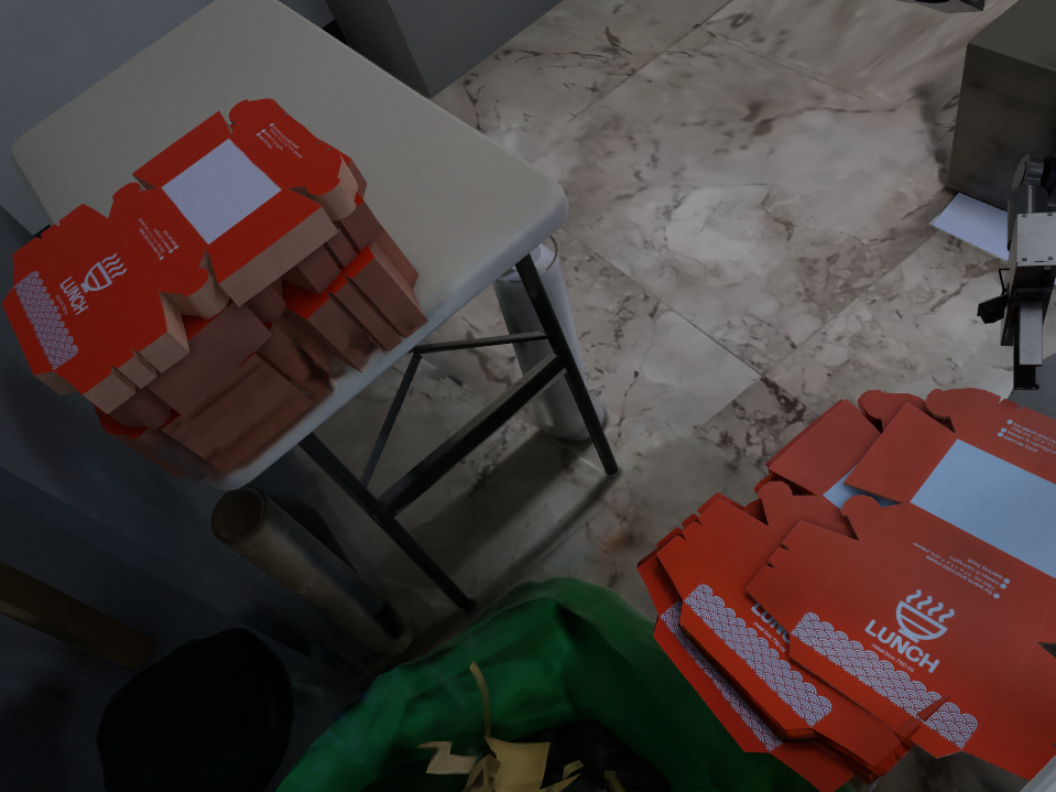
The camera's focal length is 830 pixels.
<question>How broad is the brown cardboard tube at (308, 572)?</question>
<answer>0.09 m</answer>
